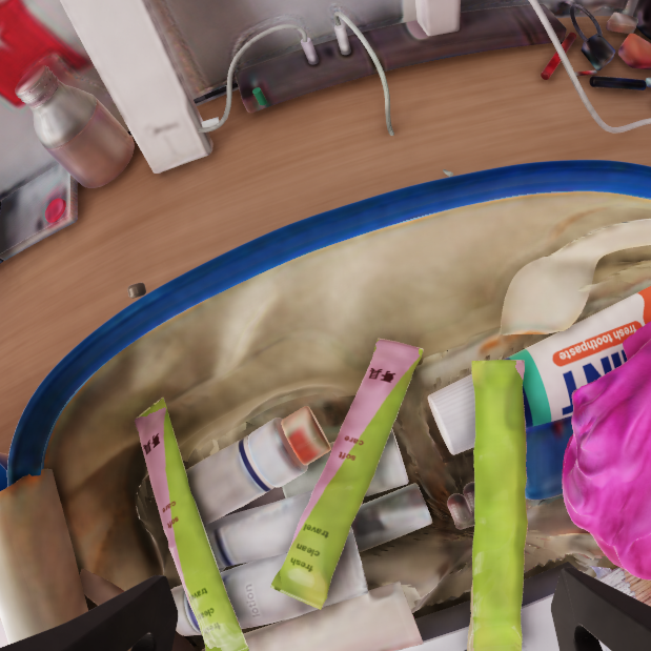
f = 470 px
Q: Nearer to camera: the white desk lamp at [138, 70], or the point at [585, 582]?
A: point at [585, 582]
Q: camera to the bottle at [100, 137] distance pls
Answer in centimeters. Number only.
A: 34.4
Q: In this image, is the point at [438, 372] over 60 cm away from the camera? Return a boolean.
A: false
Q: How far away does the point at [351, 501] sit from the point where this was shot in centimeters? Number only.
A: 20.7
